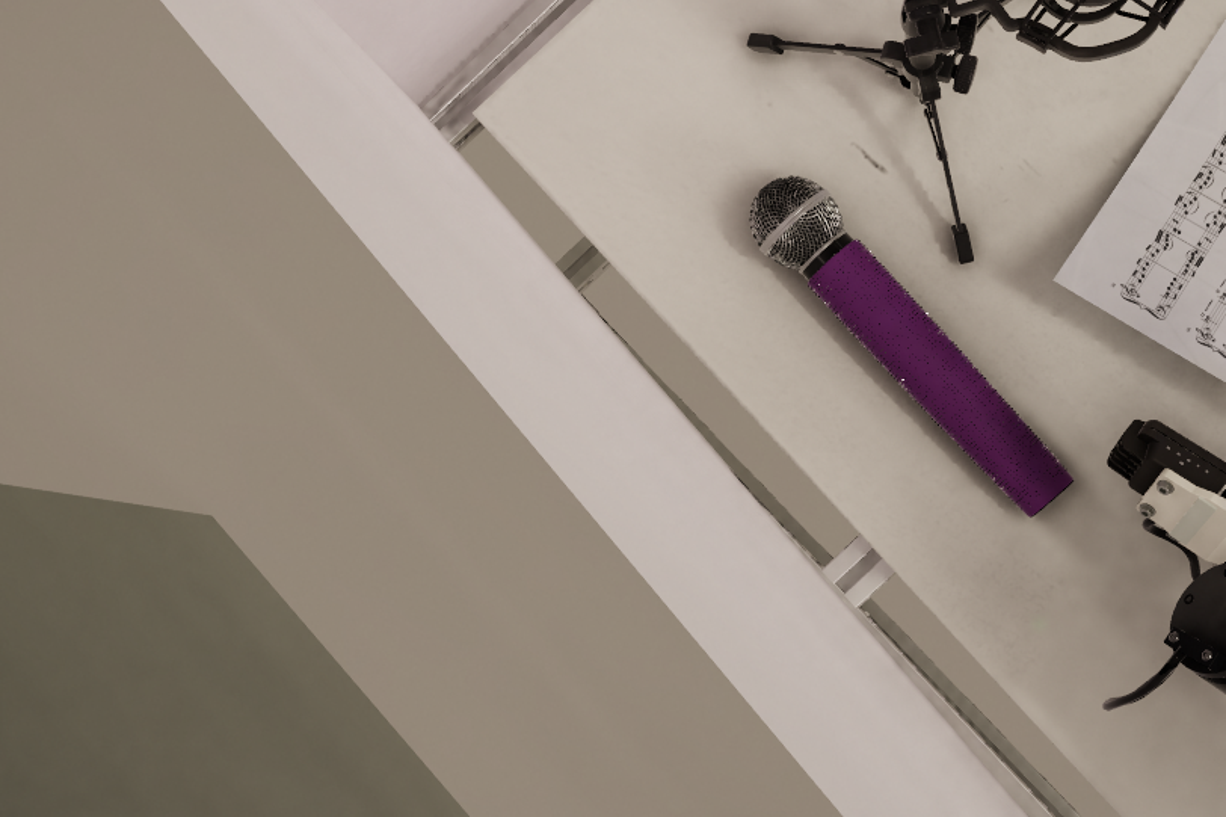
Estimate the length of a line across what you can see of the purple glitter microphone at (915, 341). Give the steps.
Actual span ≈ 23.7 cm
Edge pixels: (762, 188), (1064, 490)
Span in pixels = √((1064 − 762)² + (490 − 188)²) = 427 px
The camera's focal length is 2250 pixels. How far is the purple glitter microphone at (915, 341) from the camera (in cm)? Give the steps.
Depth = focal length × actual span ÷ span in pixels = 2250 × 23.7 ÷ 427 = 124.9 cm
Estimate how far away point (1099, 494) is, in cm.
126.7
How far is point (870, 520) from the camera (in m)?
1.291
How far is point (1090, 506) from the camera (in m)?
1.267
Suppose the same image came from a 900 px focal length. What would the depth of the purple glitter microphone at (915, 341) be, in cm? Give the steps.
Depth = focal length × actual span ÷ span in pixels = 900 × 23.7 ÷ 427 = 50.0 cm
